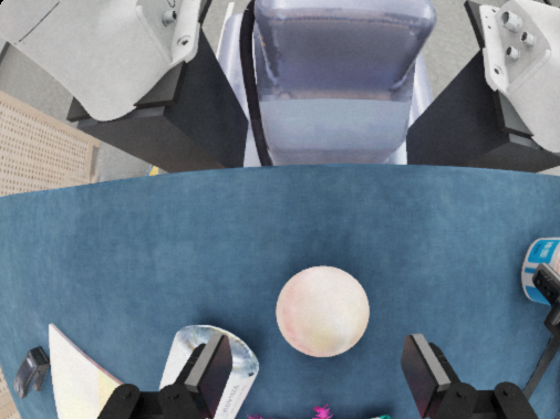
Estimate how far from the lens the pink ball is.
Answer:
Around 14.0 centimeters.
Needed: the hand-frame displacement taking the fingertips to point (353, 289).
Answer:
To get to point (353, 289): 2.3 centimeters to the right, 1.2 centimeters up and 4.0 centimeters forward.
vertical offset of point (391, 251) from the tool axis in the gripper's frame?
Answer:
For the arm to point straight at point (391, 251), its up/down shift in the gripper's frame is 1.8 centimeters up.
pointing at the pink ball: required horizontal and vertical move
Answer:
Shift 0.5 centimeters to the right and 0.4 centimeters up.
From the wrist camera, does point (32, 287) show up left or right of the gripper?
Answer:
Left, that's it.
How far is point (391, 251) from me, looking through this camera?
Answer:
Around 20.5 centimeters.
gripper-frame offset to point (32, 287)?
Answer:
The hand-frame displacement from the fingertips to point (32, 287) is 37.8 centimeters to the left, 4.6 centimeters down and 6.5 centimeters forward.
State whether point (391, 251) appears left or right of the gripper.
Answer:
Right!
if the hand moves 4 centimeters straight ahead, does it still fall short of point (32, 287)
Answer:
yes
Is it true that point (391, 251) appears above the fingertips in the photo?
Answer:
Yes.
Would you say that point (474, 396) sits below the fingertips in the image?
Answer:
Yes.
